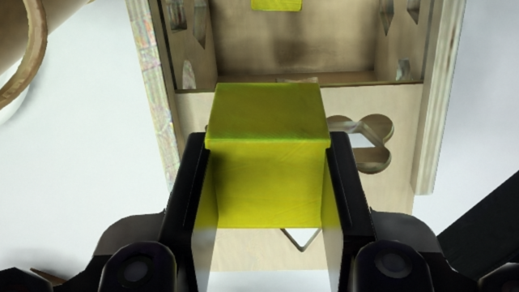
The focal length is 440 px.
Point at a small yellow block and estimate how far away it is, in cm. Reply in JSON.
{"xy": [284, 119], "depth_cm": 10.8}
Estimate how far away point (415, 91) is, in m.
0.209
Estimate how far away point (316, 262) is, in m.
0.272
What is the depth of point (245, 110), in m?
0.112
